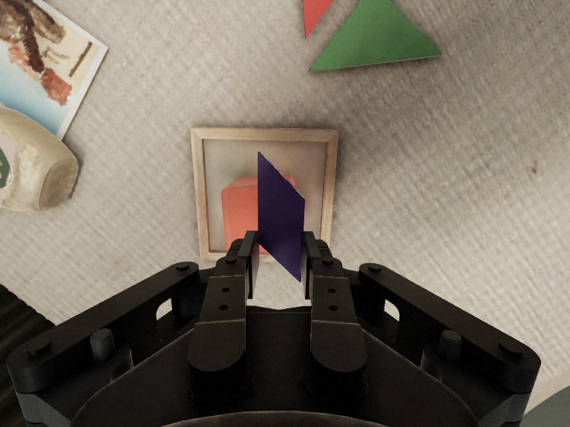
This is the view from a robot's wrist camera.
Compute the depth of the purple parallelogram at <274, 207> in camera coordinates. [cm] Tell me briefly.
15.0 centimetres, roughly.
Estimate the camera's range to the green large triangle at <389, 34>. [cm] Tell me briefly.
20.7 centimetres from the camera.
Does the gap between the lens and the point at <404, 43> exceed 10 centimetres? True or false?
true
Depth reading at the point at <30, 121>? [cm] Answer in a sentence.
The depth is 21.5 centimetres.
What's the camera's distance to the point at <463, 412>? [cm] Answer in a sentence.
It's roughly 5.6 centimetres from the lens.
Tell me the distance between the purple parallelogram at <274, 207> and the point at <259, 425>. [cm] Answer in a sentence.
My estimate is 12.6 centimetres.
